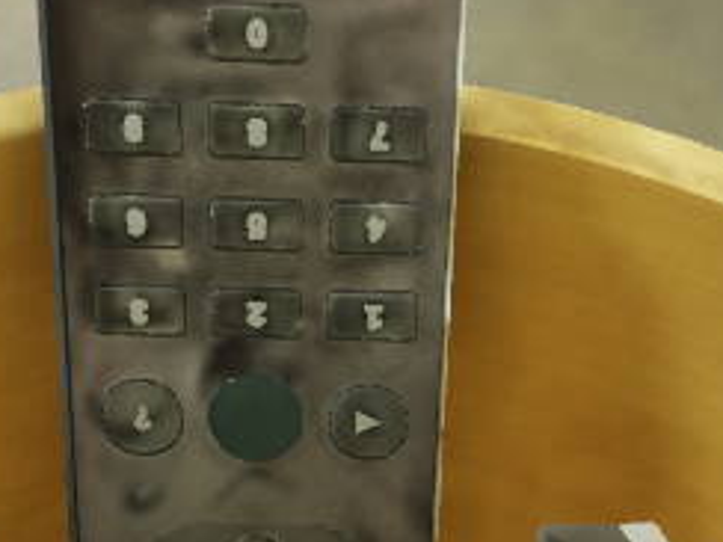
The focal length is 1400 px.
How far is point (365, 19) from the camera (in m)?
0.15
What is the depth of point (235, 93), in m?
0.15
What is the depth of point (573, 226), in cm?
18.0
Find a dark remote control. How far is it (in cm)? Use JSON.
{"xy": [241, 419], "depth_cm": 16.9}
